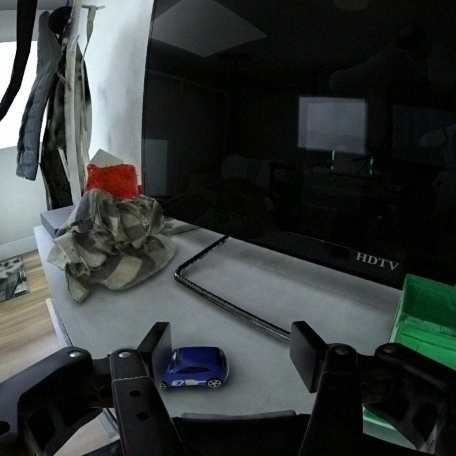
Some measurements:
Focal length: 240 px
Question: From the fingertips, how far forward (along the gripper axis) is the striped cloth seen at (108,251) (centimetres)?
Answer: Roughly 17.3 centimetres.

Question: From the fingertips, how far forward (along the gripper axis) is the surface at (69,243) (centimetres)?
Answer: Roughly 12.6 centimetres.

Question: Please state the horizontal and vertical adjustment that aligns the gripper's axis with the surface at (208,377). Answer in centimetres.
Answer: To line the gripper up with the surface at (208,377) in its own frame, it should move 1.6 centimetres to the left and 5.1 centimetres down.

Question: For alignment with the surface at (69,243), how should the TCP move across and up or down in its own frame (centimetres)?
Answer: It's 19.0 centimetres to the left and 4.2 centimetres up.

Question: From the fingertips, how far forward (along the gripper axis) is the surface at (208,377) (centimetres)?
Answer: Roughly 3.4 centimetres.

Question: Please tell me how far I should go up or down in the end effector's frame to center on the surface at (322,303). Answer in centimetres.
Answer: The up/down offset of the surface at (322,303) from the tool axis, in the gripper frame, is 2.7 centimetres down.

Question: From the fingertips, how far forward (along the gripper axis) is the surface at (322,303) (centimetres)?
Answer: Roughly 13.8 centimetres.

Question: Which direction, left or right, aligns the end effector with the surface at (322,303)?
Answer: From what I can see, right.

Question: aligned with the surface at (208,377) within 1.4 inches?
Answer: No.

